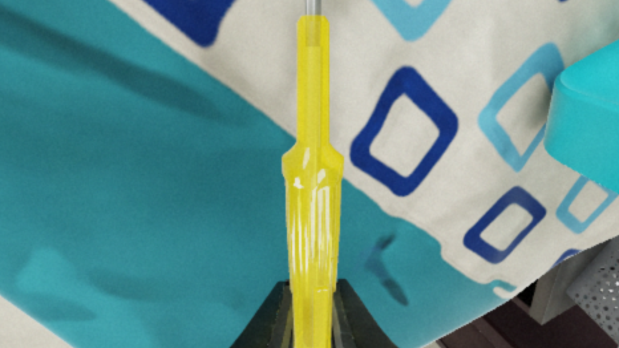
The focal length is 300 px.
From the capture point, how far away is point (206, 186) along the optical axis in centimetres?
10.6

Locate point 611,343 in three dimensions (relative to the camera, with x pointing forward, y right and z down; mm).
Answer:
(670, 712, 400)

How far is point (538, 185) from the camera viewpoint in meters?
0.174

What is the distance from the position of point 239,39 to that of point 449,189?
0.108 meters

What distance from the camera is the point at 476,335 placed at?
874 mm

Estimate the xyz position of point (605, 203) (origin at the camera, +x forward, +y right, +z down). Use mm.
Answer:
(206, 208, 22)

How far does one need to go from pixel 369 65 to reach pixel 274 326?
0.290 feet

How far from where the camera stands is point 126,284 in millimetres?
114

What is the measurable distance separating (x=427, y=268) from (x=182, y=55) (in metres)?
0.144

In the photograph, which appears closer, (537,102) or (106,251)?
(106,251)

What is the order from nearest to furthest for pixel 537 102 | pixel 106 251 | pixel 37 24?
pixel 37 24 < pixel 106 251 < pixel 537 102

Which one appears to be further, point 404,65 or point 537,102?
point 537,102

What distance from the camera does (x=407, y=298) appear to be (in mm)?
163

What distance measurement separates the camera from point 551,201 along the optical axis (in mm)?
186

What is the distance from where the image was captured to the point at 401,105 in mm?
117

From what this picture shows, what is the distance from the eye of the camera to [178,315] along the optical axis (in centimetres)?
12.8

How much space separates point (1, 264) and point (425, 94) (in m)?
0.157

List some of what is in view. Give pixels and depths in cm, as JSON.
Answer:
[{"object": "yellow screwdriver", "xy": [315, 174], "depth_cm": 6.2}]
